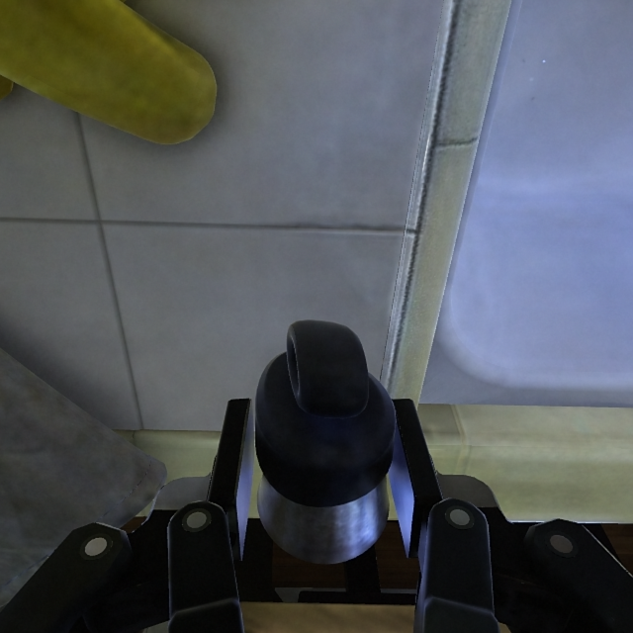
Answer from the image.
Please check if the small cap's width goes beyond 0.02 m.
yes
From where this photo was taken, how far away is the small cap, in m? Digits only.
0.121
